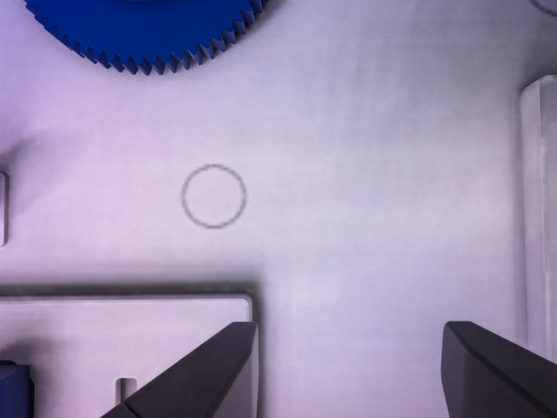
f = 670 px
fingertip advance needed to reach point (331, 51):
2.6 in.
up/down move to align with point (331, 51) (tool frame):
Up 1.7 in.
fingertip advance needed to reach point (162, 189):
2.2 in.
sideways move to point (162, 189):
Left 1.6 in.
